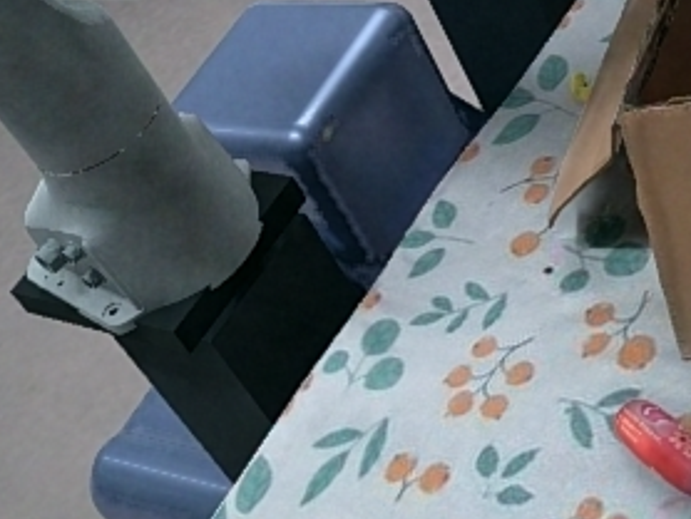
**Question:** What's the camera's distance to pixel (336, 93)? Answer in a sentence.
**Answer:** The camera is separated from pixel (336, 93) by 1380 mm.

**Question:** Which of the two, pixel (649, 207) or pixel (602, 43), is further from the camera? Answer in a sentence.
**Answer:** Between pixel (649, 207) and pixel (602, 43), the one lying at greater depth is pixel (602, 43).

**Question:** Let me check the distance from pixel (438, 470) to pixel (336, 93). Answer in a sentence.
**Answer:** The vector from pixel (438, 470) to pixel (336, 93) has a length of 469 mm.

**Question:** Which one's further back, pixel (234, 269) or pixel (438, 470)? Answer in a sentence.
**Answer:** Between pixel (234, 269) and pixel (438, 470), the one lying at greater depth is pixel (234, 269).

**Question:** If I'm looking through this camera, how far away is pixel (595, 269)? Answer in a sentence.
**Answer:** The distance between the lens and pixel (595, 269) is 1084 mm.

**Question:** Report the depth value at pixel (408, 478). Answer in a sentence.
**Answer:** Pixel (408, 478) lies at roughly 1024 mm from the camera.

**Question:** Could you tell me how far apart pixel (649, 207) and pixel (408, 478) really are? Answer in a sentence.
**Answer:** The straight-line distance between pixel (649, 207) and pixel (408, 478) is 244 mm.

